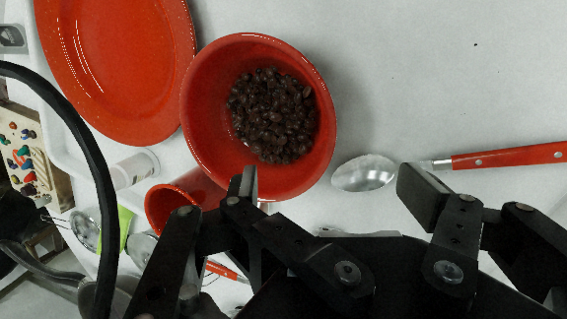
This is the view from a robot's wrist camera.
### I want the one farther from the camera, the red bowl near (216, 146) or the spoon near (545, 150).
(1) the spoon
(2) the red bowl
2

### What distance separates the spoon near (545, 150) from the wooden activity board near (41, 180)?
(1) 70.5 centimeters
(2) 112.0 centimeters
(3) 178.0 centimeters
1

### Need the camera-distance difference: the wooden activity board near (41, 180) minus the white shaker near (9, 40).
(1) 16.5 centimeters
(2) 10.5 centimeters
2

